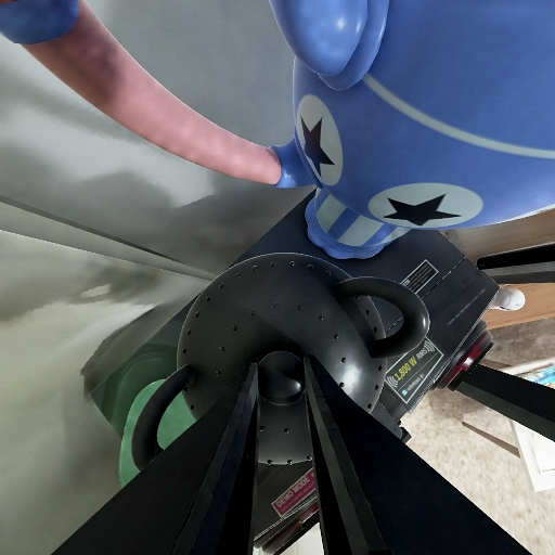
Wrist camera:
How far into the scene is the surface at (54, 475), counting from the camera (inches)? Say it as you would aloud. Nine inches.
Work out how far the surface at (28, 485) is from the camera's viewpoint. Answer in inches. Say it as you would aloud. Nine inches.
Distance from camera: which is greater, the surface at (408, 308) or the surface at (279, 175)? The surface at (279, 175).
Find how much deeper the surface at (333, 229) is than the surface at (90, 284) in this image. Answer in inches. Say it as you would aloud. Two inches.
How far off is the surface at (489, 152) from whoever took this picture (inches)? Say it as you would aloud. Two inches.
